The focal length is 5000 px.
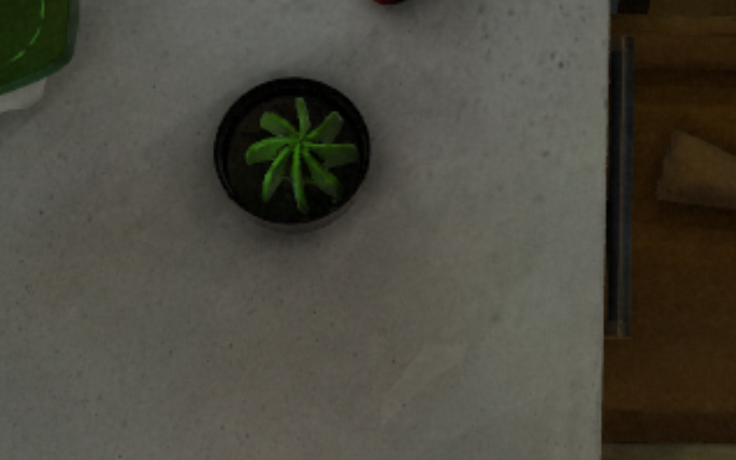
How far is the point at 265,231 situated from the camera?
8.833 feet

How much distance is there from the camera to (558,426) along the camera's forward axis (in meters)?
2.670

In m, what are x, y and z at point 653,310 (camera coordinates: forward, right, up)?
(2.993, 0.171, -0.048)

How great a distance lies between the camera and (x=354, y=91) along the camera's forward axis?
2.706 meters

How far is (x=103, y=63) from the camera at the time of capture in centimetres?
271.1

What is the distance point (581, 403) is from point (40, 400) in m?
0.289

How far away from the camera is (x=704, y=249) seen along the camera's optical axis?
3000mm

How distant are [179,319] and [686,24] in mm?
418

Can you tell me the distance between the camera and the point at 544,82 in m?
2.705

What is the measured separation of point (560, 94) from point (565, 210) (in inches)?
2.52

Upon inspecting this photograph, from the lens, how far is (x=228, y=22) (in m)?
2.714

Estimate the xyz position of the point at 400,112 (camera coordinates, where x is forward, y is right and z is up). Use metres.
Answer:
(2.703, 0.018, 0.063)

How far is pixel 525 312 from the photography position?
8.798ft

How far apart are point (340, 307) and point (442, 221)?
0.237ft

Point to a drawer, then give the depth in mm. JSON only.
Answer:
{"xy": [621, 87], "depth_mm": 2776}
